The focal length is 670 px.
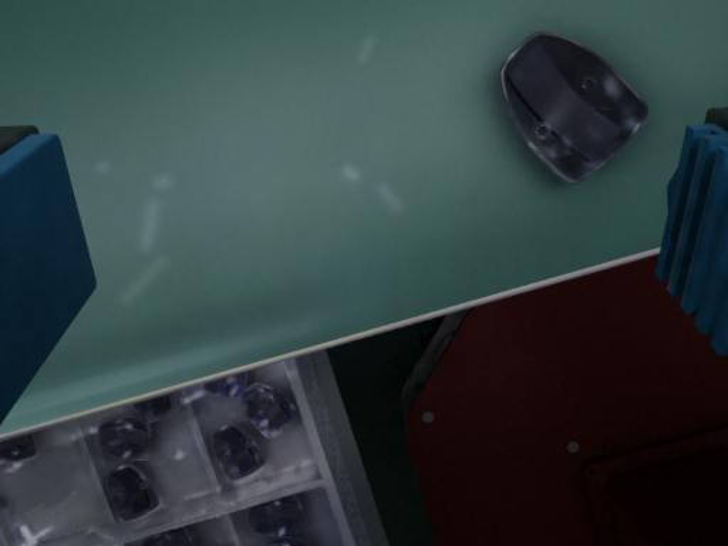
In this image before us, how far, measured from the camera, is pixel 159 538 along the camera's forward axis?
0.55 m

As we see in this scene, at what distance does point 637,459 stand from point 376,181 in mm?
589

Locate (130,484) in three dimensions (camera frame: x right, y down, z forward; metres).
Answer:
(-0.191, 0.172, 0.544)

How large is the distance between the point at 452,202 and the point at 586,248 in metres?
0.05

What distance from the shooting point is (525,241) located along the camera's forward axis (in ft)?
0.74

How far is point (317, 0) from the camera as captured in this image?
0.22 metres

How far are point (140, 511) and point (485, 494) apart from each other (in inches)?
14.05

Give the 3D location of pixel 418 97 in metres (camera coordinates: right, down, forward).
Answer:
(0.018, -0.058, 0.219)

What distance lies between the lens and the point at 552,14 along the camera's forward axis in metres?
0.22

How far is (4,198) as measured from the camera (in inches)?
2.66

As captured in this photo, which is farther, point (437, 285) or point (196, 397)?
point (196, 397)

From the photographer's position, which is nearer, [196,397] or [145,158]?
[145,158]

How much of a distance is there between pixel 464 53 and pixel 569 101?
3.7cm

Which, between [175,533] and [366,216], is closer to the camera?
[366,216]

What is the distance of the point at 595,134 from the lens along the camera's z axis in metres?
0.21

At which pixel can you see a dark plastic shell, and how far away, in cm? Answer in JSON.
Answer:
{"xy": [582, 114], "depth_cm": 21.2}

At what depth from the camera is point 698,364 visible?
0.69 metres

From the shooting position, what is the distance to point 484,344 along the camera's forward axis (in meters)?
0.69
